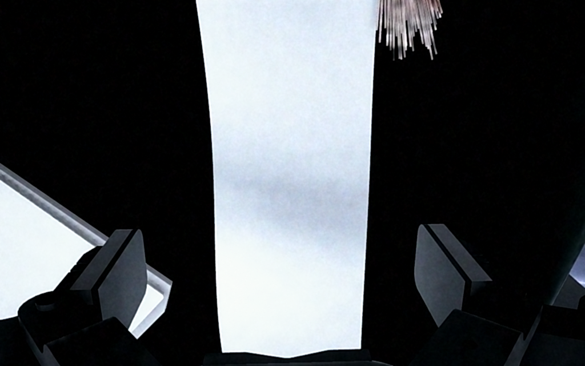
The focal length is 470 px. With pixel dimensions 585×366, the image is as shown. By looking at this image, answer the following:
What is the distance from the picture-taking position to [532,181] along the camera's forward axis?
0.205 m

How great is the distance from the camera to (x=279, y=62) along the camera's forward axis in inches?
7.28

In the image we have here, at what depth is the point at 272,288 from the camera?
0.216m

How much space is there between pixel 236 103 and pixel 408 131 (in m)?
0.072

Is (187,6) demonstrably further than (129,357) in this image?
Yes

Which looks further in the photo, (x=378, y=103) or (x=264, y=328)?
(x=264, y=328)

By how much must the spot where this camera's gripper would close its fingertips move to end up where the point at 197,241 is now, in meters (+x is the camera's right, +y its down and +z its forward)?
(-0.039, 0.006, 0.057)

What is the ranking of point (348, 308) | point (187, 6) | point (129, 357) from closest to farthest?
point (129, 357), point (187, 6), point (348, 308)

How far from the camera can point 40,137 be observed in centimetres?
19.5

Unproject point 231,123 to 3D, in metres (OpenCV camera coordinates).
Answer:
(-0.025, -0.024, 0.192)

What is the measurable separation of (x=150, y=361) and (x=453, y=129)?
15.9 cm

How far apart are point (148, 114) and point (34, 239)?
0.073 meters

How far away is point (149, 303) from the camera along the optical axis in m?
0.210

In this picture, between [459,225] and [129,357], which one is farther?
[459,225]

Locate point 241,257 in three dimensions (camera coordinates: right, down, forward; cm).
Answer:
(-2.3, 3.3, 21.1)

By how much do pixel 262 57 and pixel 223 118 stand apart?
29 mm

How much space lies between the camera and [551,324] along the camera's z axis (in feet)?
0.333

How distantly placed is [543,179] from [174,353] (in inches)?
7.46

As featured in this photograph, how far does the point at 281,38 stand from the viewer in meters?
0.182

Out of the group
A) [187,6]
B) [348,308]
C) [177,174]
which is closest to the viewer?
[187,6]

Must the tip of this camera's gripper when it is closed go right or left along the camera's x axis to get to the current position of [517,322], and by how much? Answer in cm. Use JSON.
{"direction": "right", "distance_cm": 4.9}

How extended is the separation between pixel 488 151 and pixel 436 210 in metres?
0.033

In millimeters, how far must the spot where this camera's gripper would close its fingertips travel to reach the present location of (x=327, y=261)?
64

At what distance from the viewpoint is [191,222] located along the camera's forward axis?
0.208m

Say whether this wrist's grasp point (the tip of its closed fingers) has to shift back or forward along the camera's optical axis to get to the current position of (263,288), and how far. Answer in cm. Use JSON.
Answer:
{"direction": "forward", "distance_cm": 6.3}

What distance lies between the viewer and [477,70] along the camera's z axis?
18.9 cm

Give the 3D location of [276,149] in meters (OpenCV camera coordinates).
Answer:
(-0.007, -0.014, 0.196)
